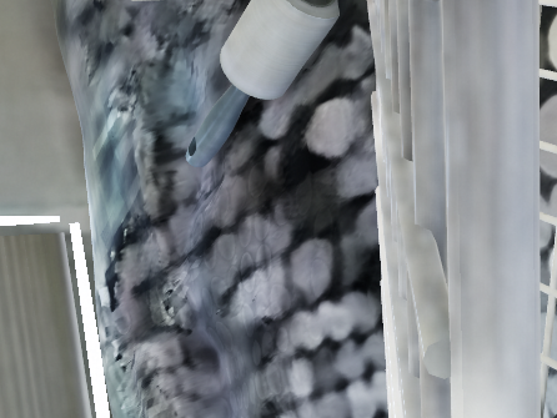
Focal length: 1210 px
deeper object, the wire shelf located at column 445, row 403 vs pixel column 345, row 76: Pixel column 345, row 76.
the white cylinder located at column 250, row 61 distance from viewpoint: 36.4 in.
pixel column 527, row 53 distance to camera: 3.1 in.
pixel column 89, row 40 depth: 50.4 in.
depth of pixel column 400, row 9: 5.3 in.
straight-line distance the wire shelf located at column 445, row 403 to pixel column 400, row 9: 1.8 in.
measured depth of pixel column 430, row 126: 4.3 in.
